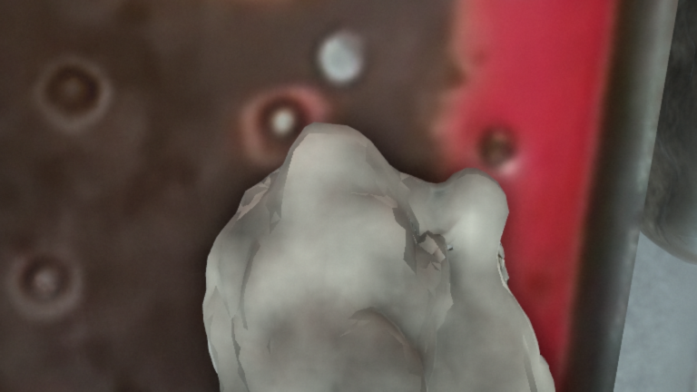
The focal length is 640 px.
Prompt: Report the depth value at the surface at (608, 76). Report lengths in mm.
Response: 134 mm

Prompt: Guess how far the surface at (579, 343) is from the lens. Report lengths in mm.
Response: 133 mm

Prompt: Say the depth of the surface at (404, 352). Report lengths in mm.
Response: 109 mm

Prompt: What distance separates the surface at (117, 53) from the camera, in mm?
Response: 138 mm

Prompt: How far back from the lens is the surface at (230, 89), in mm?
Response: 138 mm

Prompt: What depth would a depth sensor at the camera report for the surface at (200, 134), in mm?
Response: 138 mm

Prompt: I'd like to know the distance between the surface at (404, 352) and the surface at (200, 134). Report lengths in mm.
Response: 64 mm

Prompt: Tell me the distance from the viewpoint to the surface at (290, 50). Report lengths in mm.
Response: 138 mm

